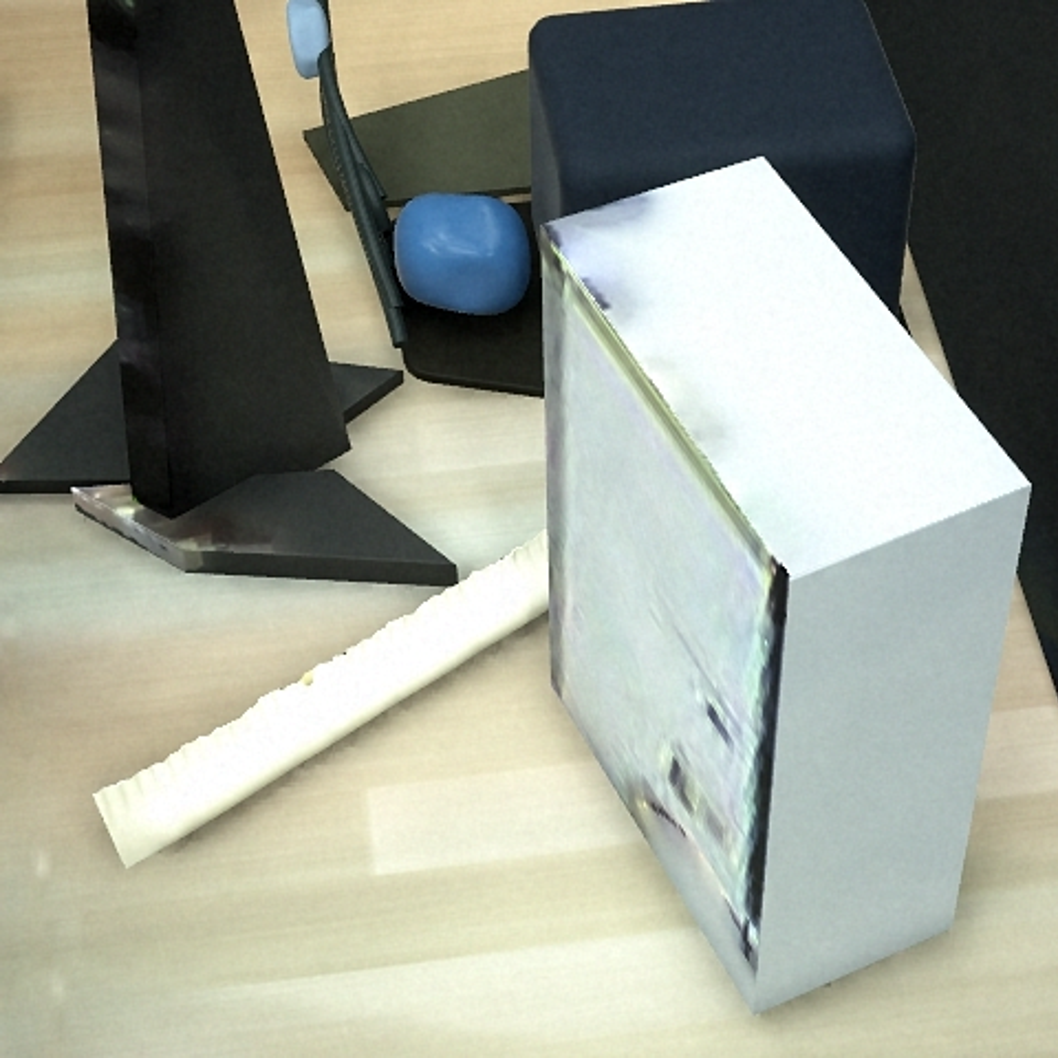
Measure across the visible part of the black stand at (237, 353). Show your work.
True span ≈ 13.7 cm
Opposite edges: (226, 575), (253, 75)
Apparent span = √((253 - 226)² + (575 - 75)²) = 501 px
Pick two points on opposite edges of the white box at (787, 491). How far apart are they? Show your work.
True span ≈ 19.1 cm
Opposite edges: (781, 178), (799, 996)
Apparent span = √((799 - 781)² + (996 - 178)²) = 818 px
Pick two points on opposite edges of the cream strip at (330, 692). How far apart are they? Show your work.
True span ≈ 1.9 cm
Opposite edges: (316, 667), (352, 729)
Apparent span = √((352 - 316)² + (729 - 667)²) = 72 px
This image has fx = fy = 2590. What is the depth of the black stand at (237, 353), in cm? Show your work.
Depth = focal length · true span / apparent span = 2590 · 13.7 / 501 = 70.8 cm
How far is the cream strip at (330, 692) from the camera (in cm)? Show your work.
Depth = focal length · true span / apparent span = 2590 · 1.9 / 72 = 68.3 cm
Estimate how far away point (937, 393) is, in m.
0.53
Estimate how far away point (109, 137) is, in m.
0.62
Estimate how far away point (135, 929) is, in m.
0.63
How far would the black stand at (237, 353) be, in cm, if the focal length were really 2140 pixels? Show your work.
Depth = focal length · true span / apparent span = 2140 · 13.7 / 501 = 58.5 cm
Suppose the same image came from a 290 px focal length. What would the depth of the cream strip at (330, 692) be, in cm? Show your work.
Depth = focal length · true span / apparent span = 290 · 1.9 / 72 = 7.7 cm
